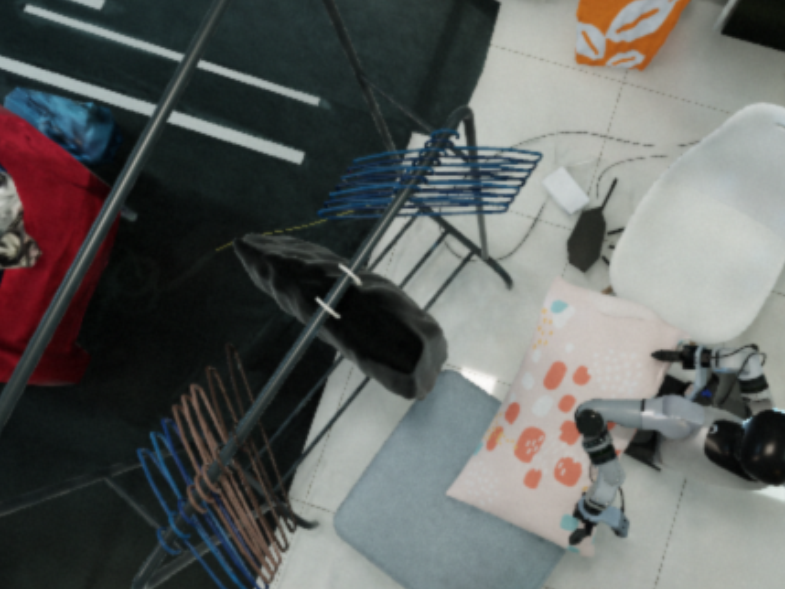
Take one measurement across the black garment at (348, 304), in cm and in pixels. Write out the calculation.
Actual size: about 52.2 cm
Edge pixels: (260, 234), (437, 374)
Size in the image = sqrt((437 - 260)^2 + (374 - 234)^2) = 226 px
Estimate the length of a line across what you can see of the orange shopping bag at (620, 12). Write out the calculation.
Actual size: about 34.5 cm
Edge pixels: (578, 8), (678, 18)
Size in the image = sqrt((678 - 578)^2 + (18 - 8)^2) = 100 px
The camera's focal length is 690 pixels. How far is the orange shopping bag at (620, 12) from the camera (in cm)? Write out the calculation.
Depth = focal length * actual size / size in the image = 690 * 34.5 / 100 = 238.1 cm
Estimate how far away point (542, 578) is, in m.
1.958
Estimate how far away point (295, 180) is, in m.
2.554
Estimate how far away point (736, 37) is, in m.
2.586
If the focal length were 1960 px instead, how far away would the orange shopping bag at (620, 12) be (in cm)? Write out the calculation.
Depth = focal length * actual size / size in the image = 1960 * 34.5 / 100 = 676.2 cm
